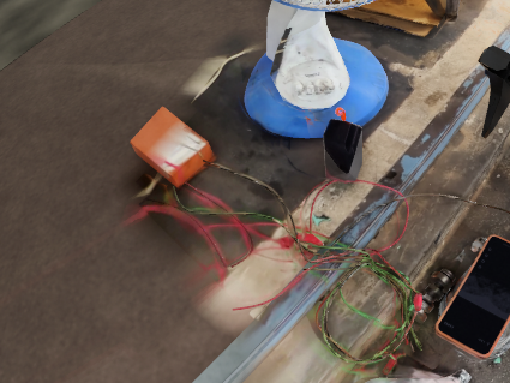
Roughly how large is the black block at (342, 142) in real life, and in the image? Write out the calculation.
Real span ≈ 11.2 cm
Opposite edges: (342, 108), (342, 182)
Span in pixels = 182 - 108 = 74 px
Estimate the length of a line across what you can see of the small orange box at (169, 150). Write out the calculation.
Real span ≈ 9.7 cm
Opposite edges: (154, 169), (189, 127)
Span in pixels = √((189 - 154)² + (169 - 127)²) = 55 px
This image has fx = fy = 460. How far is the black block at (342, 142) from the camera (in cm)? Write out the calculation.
Distance from the camera = focal length × real span / span in pixels = 460 × 11.2 / 74 = 69.6 cm
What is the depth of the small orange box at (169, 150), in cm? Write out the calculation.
Distance from the camera = focal length × real span / span in pixels = 460 × 9.7 / 55 = 81.1 cm
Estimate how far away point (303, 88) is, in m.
0.800
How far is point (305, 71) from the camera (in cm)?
83.7
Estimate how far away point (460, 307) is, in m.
0.539
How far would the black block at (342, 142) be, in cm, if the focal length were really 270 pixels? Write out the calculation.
Distance from the camera = focal length × real span / span in pixels = 270 × 11.2 / 74 = 40.9 cm
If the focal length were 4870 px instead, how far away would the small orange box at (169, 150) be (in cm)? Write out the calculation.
Distance from the camera = focal length × real span / span in pixels = 4870 × 9.7 / 55 = 858.9 cm
